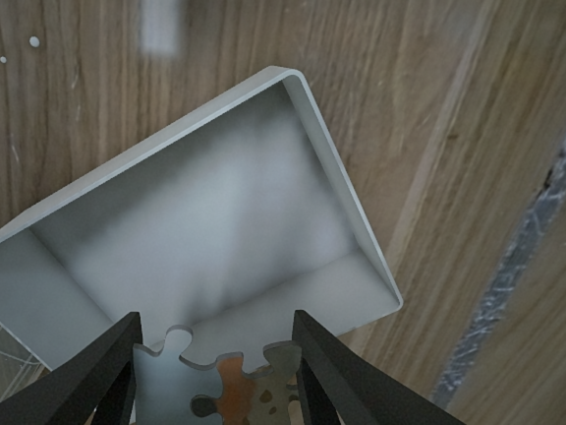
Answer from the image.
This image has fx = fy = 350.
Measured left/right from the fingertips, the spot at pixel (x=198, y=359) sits 1.4 centimetres to the left.
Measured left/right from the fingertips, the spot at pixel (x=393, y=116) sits 9.2 centimetres to the right.
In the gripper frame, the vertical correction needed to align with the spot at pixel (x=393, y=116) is 5.1 centimetres up.
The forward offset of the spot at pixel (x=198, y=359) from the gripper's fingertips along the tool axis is 5.7 centimetres.
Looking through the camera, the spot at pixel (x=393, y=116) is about 18.2 centimetres away.
